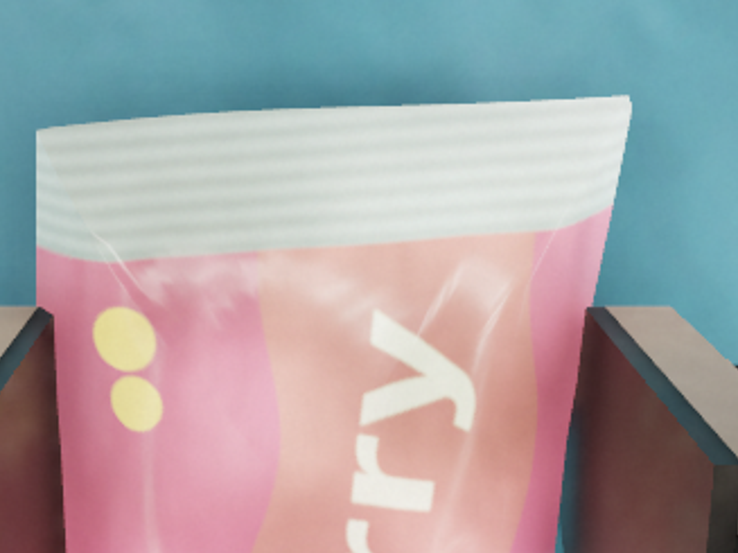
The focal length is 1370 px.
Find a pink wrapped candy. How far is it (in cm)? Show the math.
Location: (244, 405)
Edges: (58, 424), (568, 424)
Apparent size = 568 - 58 = 510 px
True size ≈ 3.8 cm
Depth = focal length · true size / apparent size = 1370 · 3.8 / 510 = 10.2 cm
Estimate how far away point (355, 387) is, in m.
0.096
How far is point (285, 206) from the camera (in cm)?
9.7
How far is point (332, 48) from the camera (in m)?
0.128
